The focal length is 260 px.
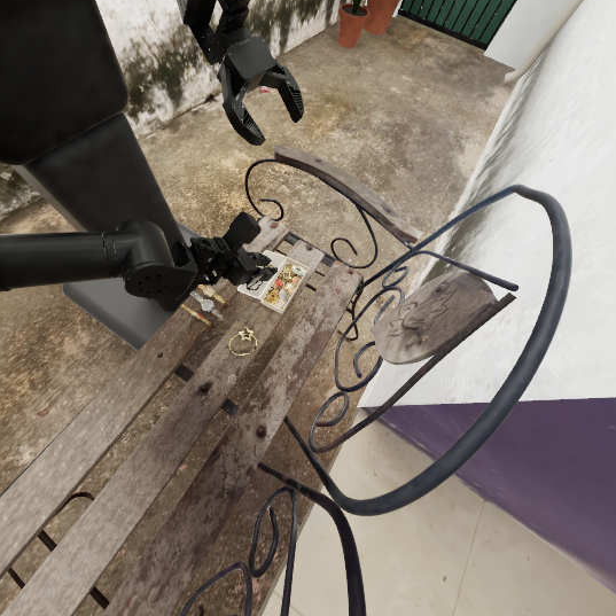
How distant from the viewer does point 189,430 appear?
56.3cm

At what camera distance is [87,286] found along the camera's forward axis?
84.7 cm

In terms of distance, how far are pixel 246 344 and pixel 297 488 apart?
1.123 feet

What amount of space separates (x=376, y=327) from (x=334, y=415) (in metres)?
0.708

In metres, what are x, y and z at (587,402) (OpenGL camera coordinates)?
(0.343, -0.111, -0.350)

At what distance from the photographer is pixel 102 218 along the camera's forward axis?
0.461m

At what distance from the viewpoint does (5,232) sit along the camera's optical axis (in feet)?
3.627

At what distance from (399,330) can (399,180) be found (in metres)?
1.594

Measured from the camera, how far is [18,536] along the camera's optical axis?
1.515ft

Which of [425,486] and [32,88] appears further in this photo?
[32,88]

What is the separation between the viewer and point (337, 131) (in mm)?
1764

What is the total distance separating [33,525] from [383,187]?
190.8 cm

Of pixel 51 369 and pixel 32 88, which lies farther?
pixel 51 369

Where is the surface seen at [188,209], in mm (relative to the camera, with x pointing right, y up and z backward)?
(-643, 541, -1317)

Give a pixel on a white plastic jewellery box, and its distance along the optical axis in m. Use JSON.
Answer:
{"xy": [280, 260], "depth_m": 0.732}

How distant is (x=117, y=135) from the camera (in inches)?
15.87

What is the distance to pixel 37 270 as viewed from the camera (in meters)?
0.322

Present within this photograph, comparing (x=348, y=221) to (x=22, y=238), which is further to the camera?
(x=348, y=221)
